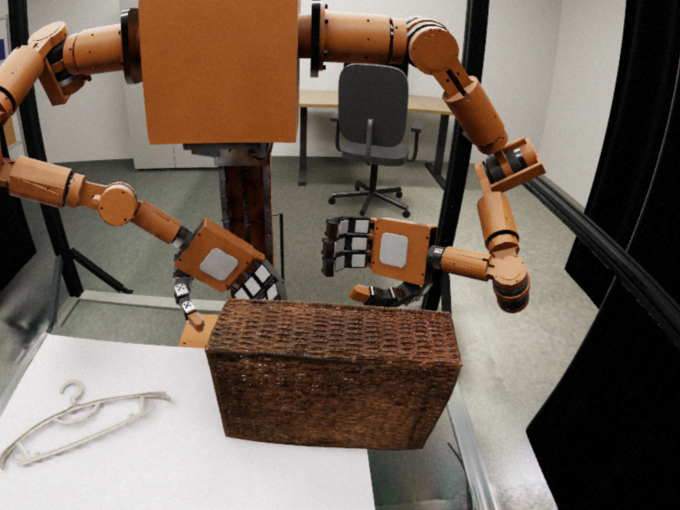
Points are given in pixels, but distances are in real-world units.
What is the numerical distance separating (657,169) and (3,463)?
5.452ft

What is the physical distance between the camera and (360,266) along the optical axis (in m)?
0.838

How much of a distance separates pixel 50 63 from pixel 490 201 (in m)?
0.977

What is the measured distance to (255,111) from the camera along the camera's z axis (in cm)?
68.2

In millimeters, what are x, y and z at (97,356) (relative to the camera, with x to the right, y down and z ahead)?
(-575, 252, 806)

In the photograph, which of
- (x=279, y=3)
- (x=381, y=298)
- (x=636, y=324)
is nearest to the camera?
(x=279, y=3)

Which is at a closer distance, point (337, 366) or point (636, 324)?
point (337, 366)

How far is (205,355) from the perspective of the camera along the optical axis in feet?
2.818

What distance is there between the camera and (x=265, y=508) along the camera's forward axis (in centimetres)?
56.8

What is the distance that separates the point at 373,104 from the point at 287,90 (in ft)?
6.259

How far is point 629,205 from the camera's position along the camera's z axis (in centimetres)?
178.6

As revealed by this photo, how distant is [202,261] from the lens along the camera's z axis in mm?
756

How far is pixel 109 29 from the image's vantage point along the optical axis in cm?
60.3

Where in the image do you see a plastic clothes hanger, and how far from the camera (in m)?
(158, 393), 0.727 m

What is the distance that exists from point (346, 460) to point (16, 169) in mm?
774

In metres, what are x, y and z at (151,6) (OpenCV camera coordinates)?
(-0.334, -0.444, 0.554)

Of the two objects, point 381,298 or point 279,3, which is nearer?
point 279,3

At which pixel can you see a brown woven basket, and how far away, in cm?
(362, 367), 55.1 cm

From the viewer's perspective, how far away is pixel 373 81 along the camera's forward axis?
2319 millimetres
